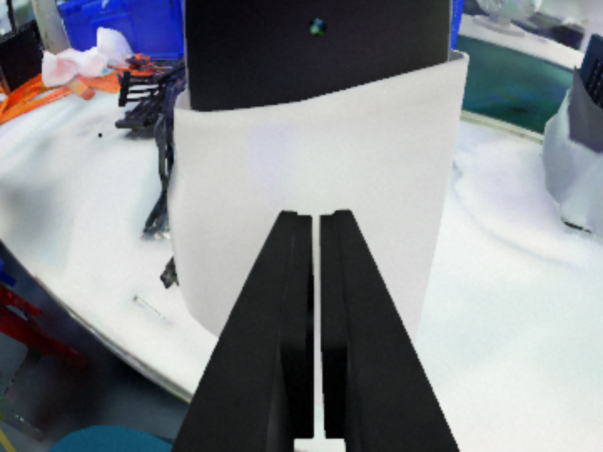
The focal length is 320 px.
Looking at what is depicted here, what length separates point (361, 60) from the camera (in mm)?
67

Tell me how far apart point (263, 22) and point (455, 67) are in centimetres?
4.4

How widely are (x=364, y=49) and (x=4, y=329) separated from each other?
3.356 feet

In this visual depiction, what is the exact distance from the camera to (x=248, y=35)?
2.55 inches

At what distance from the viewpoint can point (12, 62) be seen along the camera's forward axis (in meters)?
0.46

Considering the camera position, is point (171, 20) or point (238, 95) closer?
point (238, 95)

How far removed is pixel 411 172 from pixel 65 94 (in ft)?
2.09

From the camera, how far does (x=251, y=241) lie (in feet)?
0.26

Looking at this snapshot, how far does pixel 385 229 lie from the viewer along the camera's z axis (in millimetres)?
77

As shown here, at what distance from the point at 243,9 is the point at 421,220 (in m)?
0.07

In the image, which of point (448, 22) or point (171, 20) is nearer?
point (448, 22)

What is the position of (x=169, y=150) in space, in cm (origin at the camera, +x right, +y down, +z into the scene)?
(-10.5, -5.7, 23.6)

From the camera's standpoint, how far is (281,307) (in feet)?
0.13

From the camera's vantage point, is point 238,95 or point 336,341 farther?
point 238,95

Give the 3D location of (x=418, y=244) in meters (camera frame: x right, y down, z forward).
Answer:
(0.032, 0.005, 0.085)

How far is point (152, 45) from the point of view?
0.45 metres

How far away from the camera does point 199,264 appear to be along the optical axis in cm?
8.8

